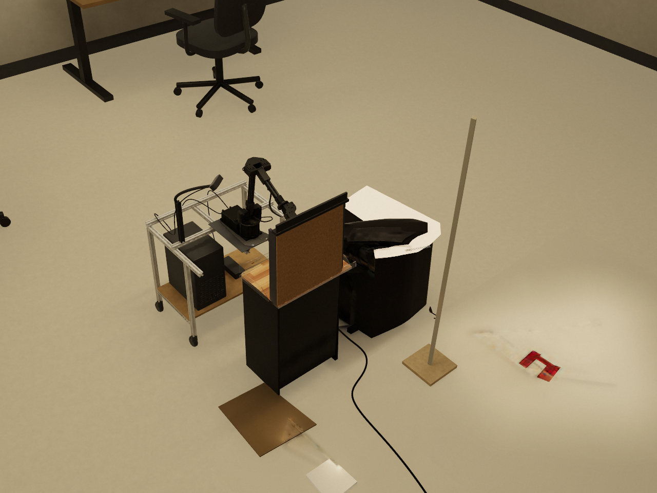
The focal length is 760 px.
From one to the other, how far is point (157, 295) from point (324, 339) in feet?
2.828

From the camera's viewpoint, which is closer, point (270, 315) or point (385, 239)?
point (270, 315)

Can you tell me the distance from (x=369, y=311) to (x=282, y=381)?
54.2 cm

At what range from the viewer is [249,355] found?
3393 mm

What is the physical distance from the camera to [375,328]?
141.98 inches

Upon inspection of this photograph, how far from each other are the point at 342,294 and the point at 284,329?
1.898 feet

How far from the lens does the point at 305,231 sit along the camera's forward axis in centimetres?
287.6

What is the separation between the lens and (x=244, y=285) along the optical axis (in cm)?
314.8

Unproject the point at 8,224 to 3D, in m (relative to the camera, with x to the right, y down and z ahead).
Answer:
(-1.766, -0.120, 4.195)

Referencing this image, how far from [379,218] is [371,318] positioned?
46.7 centimetres

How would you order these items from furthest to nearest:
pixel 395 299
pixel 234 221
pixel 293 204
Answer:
pixel 395 299
pixel 234 221
pixel 293 204

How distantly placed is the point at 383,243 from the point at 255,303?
64.5 centimetres

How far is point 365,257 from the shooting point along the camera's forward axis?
3.366 meters

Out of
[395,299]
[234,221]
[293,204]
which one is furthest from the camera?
[395,299]

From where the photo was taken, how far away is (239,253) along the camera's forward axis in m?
3.815

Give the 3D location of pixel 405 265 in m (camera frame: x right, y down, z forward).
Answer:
(0.354, 0.088, 3.481)

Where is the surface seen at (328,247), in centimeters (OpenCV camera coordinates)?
(0.1, 0.5, 302.7)

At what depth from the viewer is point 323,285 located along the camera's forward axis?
313.7cm

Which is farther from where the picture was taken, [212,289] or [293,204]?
[212,289]

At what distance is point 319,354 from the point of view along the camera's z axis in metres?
3.387

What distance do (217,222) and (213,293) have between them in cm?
35.0

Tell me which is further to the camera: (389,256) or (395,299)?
(395,299)

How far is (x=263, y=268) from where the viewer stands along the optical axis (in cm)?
316.9
